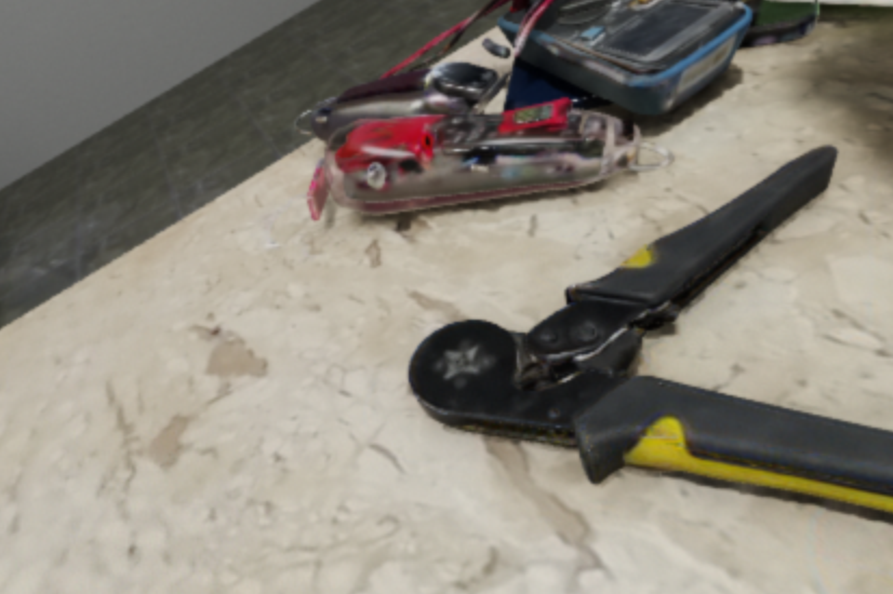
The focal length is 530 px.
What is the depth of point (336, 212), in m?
0.306
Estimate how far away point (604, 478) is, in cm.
15.9
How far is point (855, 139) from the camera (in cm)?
20.8
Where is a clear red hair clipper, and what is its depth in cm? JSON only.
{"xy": [474, 167], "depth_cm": 23.6}
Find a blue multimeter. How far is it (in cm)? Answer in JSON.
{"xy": [617, 48], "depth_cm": 24.5}
